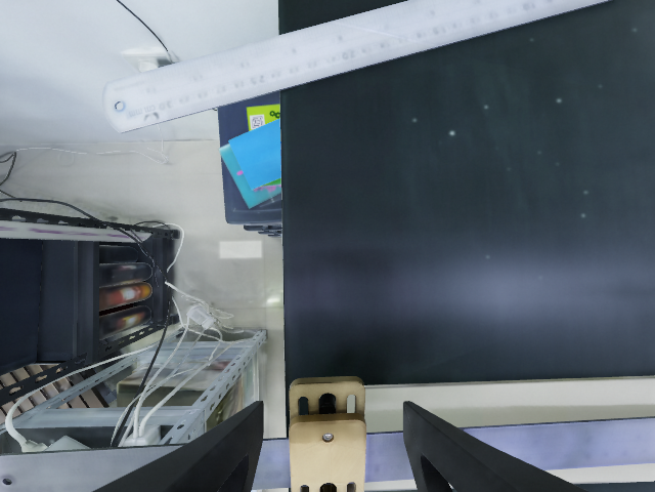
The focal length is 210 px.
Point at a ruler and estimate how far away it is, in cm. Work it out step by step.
Pixel: (309, 45)
Edges: (347, 17), (361, 68)
Span in pixels = √((361 - 347)² + (68 - 17)²) = 53 px
Physical span ≈ 2.8 cm
Depth = focal length × physical span / span in pixels = 210 × 2.8 / 53 = 11.1 cm
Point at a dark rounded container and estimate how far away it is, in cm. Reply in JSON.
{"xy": [132, 270], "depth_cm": 74.5}
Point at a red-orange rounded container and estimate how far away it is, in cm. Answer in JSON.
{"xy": [121, 291], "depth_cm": 70.5}
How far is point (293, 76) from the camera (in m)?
0.112
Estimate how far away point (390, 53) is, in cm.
11.2
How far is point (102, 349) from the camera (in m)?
0.620
